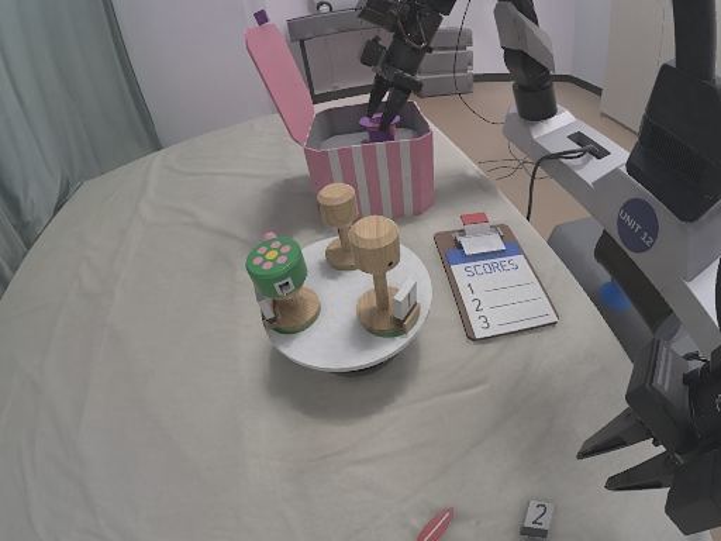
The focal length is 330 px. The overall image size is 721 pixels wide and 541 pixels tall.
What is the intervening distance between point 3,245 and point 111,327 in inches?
30.78

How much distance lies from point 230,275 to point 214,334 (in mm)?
115

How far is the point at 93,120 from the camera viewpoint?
1108mm

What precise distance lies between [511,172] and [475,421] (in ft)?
4.445

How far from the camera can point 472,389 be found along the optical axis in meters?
0.324

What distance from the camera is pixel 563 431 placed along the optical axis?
0.268 m

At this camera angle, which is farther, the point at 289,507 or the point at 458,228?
the point at 458,228

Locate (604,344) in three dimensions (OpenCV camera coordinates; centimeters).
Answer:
(30.3, 9.2, 32.5)

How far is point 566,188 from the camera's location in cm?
45.5

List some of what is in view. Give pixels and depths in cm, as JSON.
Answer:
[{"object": "stand", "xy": [379, 310], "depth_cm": 30.6}, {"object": "feather", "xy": [438, 527], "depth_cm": 22.5}, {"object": "clipboard", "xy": [483, 241], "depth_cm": 45.4}, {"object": "green hat", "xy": [278, 254], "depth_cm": 27.5}, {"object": "score card", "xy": [490, 295], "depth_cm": 39.6}]

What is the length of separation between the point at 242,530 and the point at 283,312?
0.232 meters

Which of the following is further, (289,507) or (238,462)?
(238,462)

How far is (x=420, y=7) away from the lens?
14.22 inches

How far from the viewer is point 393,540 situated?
227 millimetres

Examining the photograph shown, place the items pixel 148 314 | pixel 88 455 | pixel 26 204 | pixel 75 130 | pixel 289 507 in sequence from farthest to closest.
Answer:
pixel 75 130, pixel 26 204, pixel 148 314, pixel 88 455, pixel 289 507

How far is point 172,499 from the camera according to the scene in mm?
261

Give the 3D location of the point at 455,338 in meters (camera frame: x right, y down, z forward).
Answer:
(0.112, 0.080, 0.372)

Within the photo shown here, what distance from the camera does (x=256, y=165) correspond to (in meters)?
0.785
